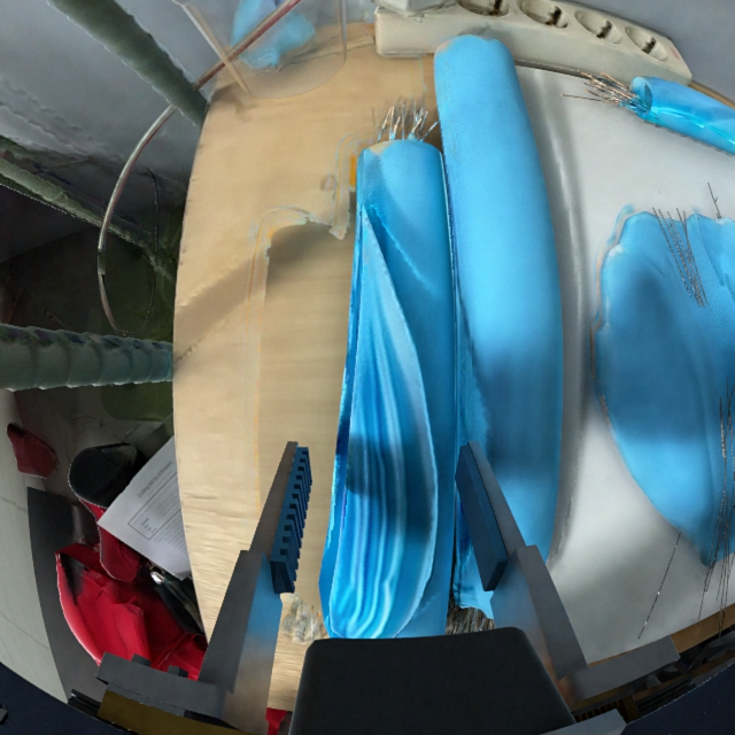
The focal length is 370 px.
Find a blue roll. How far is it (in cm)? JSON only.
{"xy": [399, 397], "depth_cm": 11.8}
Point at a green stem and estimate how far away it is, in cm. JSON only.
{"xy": [53, 349], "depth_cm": 10.5}
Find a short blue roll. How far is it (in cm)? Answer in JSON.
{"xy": [691, 113], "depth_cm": 13.2}
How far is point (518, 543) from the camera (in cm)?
8.1
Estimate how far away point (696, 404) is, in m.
0.138
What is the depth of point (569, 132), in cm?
16.6
